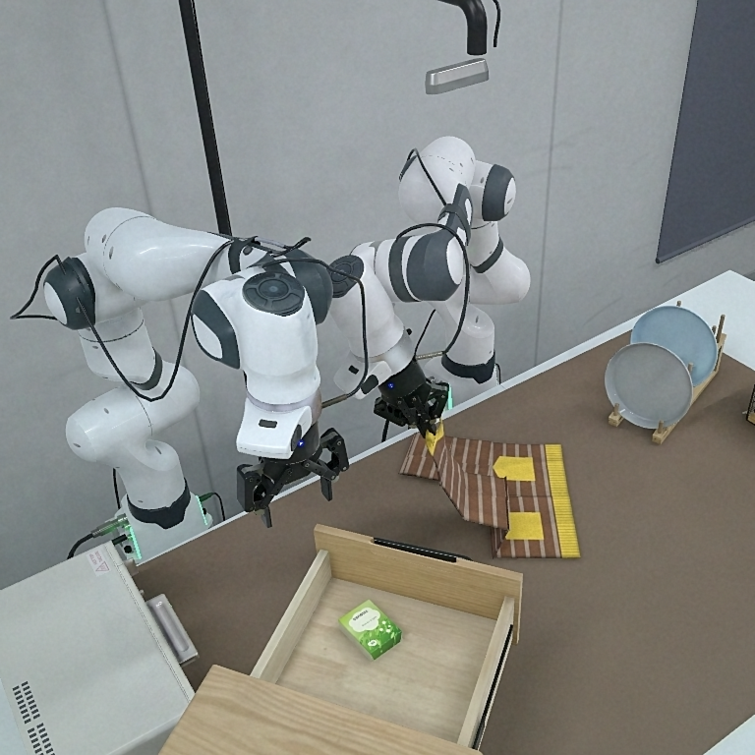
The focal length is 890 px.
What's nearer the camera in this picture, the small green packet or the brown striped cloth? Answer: the small green packet
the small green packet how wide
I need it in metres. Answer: ~0.08 m
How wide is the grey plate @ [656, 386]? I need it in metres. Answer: ~0.18 m
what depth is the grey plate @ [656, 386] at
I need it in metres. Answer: ~1.81 m
